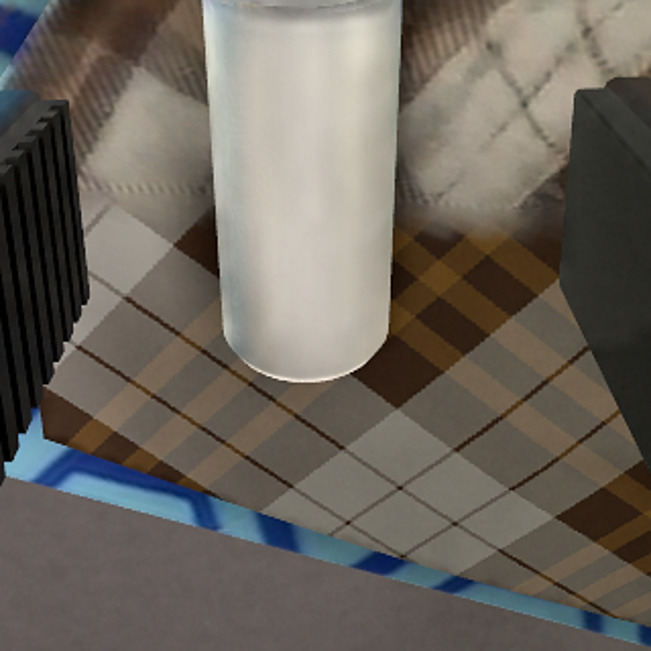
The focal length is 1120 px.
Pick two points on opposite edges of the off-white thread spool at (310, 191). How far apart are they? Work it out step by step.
True size ≈ 2.5 cm
Opposite edges: (213, 191), (394, 191)
Size in pixels = 394 − 213 = 181 px
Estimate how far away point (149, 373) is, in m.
0.204
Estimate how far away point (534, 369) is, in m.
0.195
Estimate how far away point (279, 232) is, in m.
0.152
